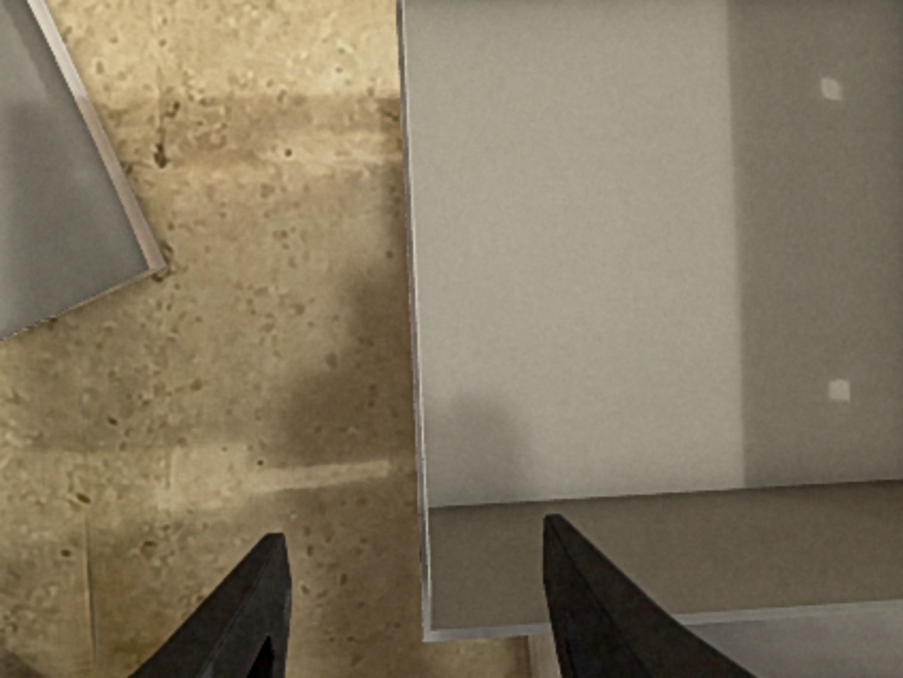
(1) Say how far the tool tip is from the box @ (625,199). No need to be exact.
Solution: 6 in
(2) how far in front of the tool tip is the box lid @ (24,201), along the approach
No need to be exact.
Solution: 11 in
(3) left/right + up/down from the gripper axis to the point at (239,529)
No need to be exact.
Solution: Left: 4 in and down: 8 in
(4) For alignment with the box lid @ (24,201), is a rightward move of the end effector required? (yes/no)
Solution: No
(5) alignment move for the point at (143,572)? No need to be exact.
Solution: Left: 7 in and down: 9 in
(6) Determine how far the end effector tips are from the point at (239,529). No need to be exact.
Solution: 13 in
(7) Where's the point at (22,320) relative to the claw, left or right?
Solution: Left
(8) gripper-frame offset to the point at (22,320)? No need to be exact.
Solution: Left: 9 in, down: 3 in and forward: 10 in
